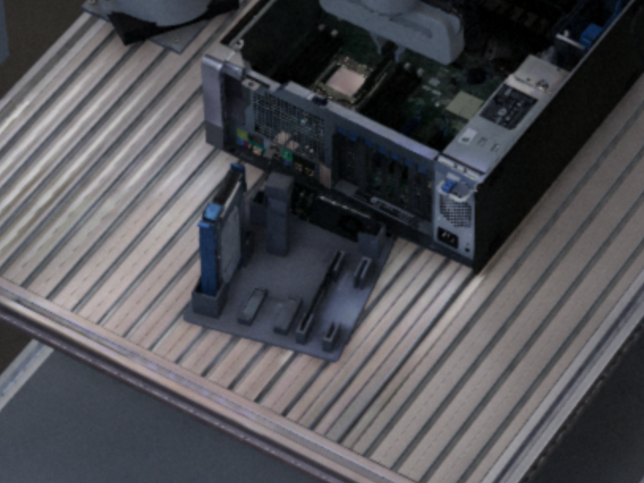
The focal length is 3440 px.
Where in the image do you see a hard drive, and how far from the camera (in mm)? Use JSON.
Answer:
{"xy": [220, 254], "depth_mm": 4323}

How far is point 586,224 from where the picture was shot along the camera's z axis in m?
4.49

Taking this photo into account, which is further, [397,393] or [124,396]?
[124,396]

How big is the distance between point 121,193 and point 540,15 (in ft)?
2.02

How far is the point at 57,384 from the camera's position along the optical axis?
4973 millimetres

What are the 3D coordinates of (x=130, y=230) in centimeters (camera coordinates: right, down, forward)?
(-24.9, -1.4, 448.4)

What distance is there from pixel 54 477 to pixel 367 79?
80.0 cm

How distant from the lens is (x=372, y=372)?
4322 millimetres

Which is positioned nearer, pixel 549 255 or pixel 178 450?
pixel 549 255

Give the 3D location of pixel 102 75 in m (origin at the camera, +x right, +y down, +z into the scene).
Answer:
(-0.298, -0.225, 4.669)

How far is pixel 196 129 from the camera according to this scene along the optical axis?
15.100 ft

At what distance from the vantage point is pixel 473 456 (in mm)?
4233

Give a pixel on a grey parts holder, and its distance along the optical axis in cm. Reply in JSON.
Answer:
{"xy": [276, 300], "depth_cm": 439.4}

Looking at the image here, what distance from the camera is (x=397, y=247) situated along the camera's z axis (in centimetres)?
445.9

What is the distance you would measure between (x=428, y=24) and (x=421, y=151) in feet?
0.56

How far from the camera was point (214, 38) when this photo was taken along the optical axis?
472.0 cm

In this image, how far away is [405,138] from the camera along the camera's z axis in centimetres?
435.2

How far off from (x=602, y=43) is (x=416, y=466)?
63.5 cm
